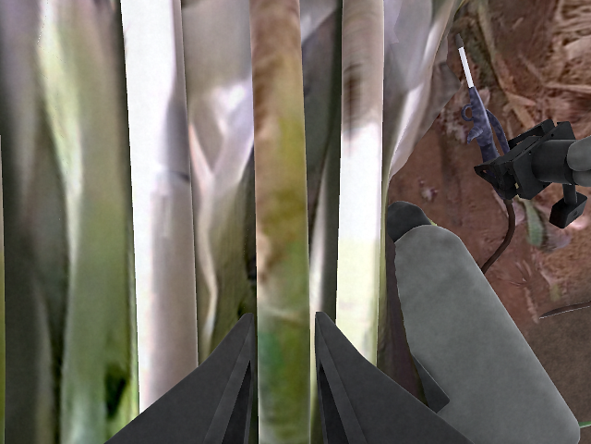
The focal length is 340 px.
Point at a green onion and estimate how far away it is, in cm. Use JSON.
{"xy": [358, 44], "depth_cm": 15.5}
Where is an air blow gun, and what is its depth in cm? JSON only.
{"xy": [482, 120], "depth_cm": 53.0}
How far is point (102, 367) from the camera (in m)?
0.125
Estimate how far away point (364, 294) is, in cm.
14.1
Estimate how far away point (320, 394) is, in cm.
9.9
